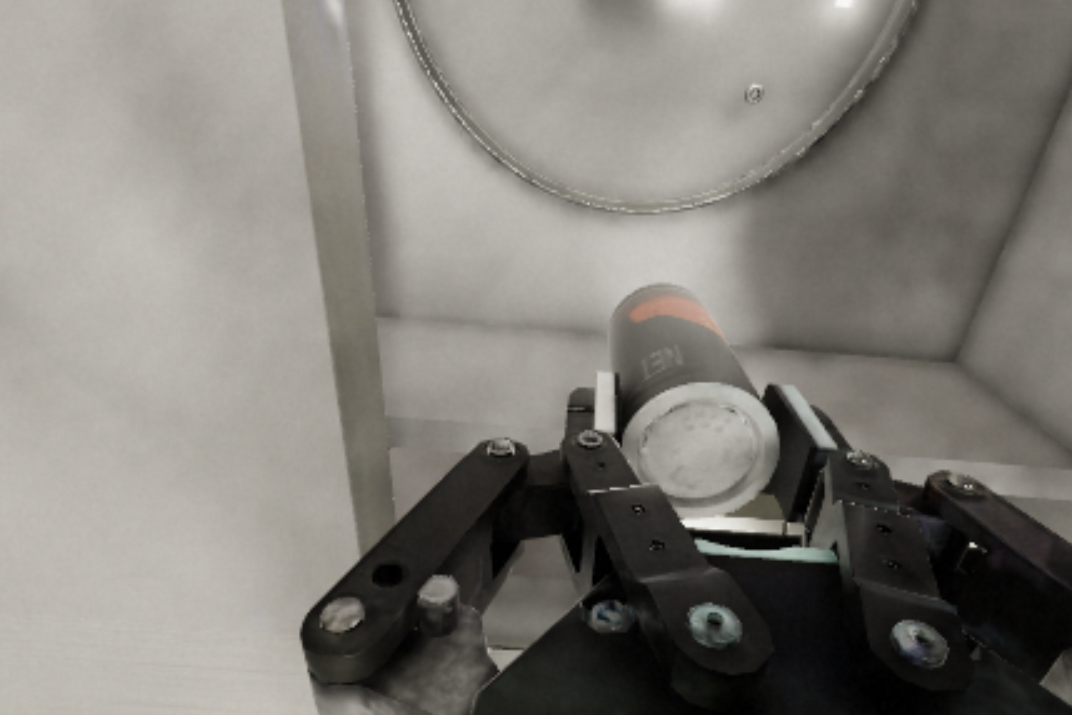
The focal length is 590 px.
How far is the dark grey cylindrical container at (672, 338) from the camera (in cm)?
19.5
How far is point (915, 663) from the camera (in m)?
0.070
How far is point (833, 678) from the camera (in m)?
0.078
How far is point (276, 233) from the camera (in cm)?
14.7
